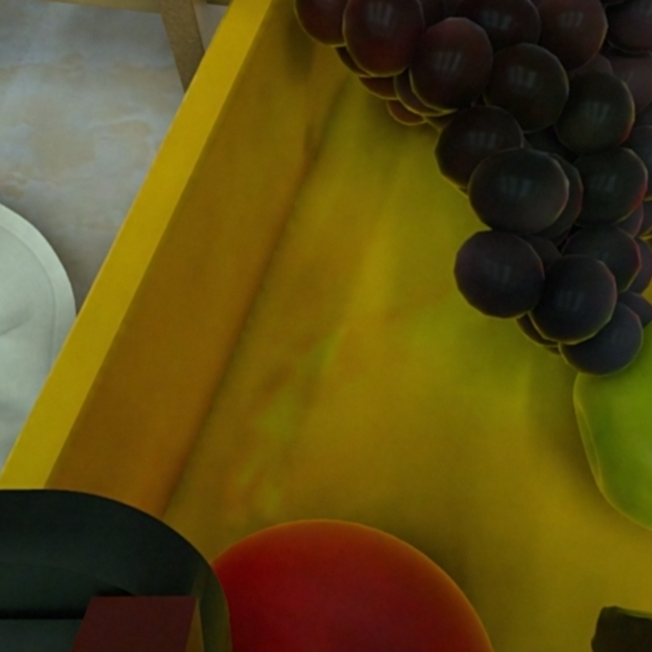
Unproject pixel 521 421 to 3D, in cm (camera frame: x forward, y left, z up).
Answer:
(21.8, -6.1, -3.0)

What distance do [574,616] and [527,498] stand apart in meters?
0.036

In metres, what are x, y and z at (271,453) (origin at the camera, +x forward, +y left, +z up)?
(0.214, 0.016, -0.039)

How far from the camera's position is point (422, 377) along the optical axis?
222mm

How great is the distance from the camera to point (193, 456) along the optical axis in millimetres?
213

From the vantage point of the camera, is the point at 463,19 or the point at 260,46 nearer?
the point at 463,19

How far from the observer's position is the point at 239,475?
212 mm

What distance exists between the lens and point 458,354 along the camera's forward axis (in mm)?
224

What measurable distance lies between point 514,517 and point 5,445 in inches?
5.63

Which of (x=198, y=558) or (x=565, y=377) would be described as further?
(x=565, y=377)

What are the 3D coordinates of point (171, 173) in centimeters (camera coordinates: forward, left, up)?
(17.1, 3.7, 3.7)

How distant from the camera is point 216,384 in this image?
0.715 feet

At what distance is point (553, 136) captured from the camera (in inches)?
7.16

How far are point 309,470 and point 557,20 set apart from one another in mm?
138

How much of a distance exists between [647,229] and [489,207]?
80 millimetres

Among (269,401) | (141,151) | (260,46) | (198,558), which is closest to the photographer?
(198,558)

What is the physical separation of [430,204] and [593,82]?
0.260 feet

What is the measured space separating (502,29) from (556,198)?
0.047 meters

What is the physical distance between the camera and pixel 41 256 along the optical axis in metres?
0.200

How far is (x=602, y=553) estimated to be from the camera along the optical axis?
0.207 metres

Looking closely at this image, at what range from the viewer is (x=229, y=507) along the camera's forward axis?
8.26 inches

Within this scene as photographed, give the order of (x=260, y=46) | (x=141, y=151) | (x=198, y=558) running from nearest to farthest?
(x=198, y=558), (x=260, y=46), (x=141, y=151)

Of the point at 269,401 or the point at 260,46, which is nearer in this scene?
the point at 260,46
